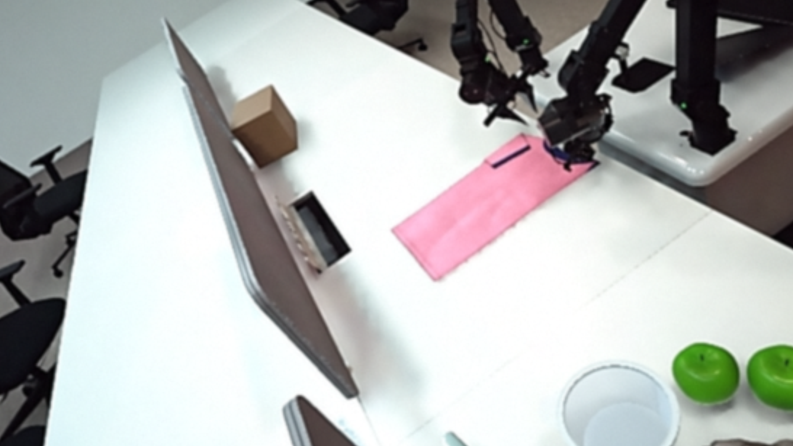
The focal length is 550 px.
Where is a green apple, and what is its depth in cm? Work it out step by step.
Position in the image: (785, 381)
Opposite edges: (785, 344), (785, 411)
Apparent span = 411 − 344 = 67 px
Real span ≈ 8.0 cm
Distance from the camera = focal length × real span ÷ apparent span = 550 × 8.0 ÷ 67 = 65.7 cm
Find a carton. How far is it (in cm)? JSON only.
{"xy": [262, 141], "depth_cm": 180.7}
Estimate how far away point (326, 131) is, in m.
1.86
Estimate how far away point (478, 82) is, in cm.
117.1
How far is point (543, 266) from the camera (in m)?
1.04
